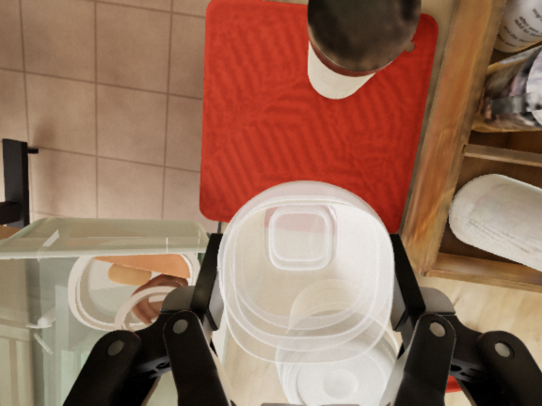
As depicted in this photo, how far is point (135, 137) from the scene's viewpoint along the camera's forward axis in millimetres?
1195

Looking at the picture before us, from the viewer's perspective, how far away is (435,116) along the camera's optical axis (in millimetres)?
204

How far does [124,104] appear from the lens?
1.171m

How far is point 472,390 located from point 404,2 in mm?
158

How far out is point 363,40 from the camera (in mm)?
118

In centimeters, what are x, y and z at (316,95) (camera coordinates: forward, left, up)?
(22.1, -4.0, 9.1)

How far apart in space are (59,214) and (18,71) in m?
0.611

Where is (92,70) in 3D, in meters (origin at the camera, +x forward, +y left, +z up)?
(1.159, 0.716, 0.540)

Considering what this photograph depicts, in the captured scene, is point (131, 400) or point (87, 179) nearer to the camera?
point (131, 400)

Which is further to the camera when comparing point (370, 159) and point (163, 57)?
point (163, 57)

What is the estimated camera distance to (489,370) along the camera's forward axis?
7.7 cm

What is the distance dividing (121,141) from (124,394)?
4.240 feet

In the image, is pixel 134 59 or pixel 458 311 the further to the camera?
pixel 134 59

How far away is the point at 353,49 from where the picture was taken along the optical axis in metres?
0.119

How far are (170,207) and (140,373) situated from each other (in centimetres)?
121.2

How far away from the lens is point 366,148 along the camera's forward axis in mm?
224

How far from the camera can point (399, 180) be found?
0.742 feet
